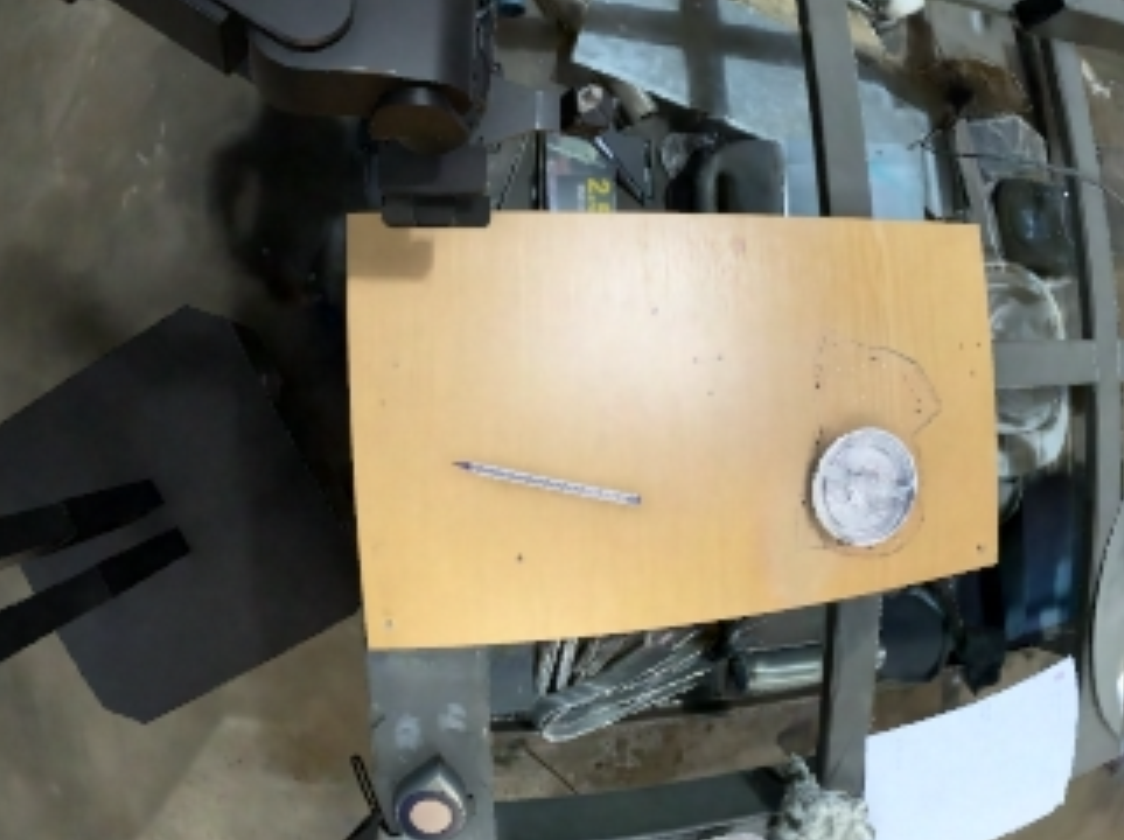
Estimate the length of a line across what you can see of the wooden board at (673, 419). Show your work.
True size ≈ 33.6 cm
Opposite edges: (665, 214), (681, 625)
Apparent size = √((681 - 665)² + (625 - 214)²) = 411 px
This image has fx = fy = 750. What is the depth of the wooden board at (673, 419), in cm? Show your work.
Depth = focal length · true size / apparent size = 750 · 33.6 / 411 = 61.3 cm
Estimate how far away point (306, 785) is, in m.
1.326
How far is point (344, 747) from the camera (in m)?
1.355
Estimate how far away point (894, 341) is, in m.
0.635
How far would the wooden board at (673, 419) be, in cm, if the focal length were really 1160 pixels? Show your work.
Depth = focal length · true size / apparent size = 1160 · 33.6 / 411 = 94.8 cm
